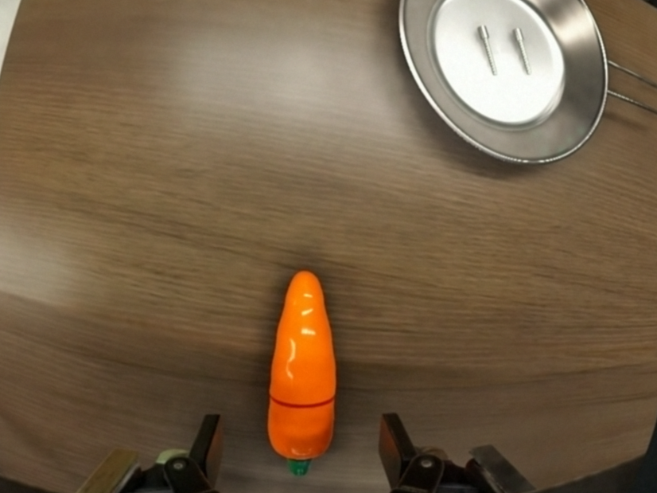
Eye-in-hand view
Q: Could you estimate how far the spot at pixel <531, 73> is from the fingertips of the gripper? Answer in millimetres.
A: 226 mm.
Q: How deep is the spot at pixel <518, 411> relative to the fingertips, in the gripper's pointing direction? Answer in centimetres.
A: 4.5 cm.
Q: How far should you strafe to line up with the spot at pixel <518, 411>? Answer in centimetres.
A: Right: 14.1 cm.
